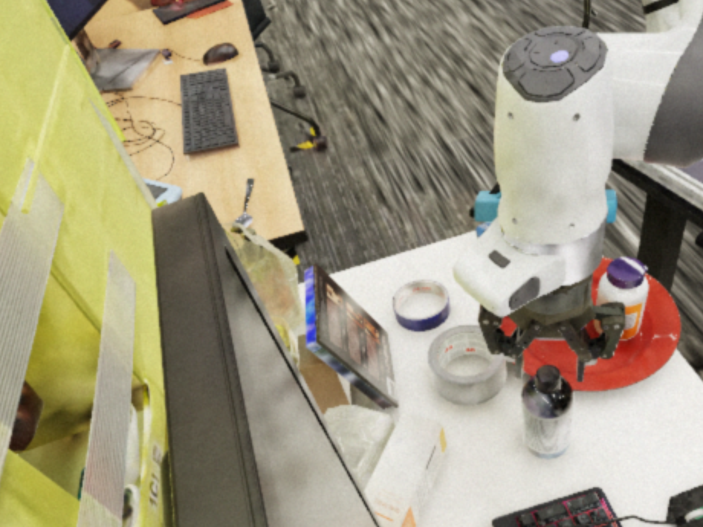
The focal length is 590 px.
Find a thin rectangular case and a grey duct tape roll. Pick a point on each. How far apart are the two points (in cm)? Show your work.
Thin rectangular case: pixel (362, 341), depth ≈ 79.3 cm
Grey duct tape roll: pixel (471, 394), depth ≈ 77.3 cm
Difference across the image ≈ 16.0 cm
Depth difference = 79.3 − 77.3 = 2.0 cm
Distance = √(difference across the image² + depth difference²) = √(16.0² + 2.0²) = 16.1 cm
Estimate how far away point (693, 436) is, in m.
0.723
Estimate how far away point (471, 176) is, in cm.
241.3
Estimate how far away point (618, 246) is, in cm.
202.9
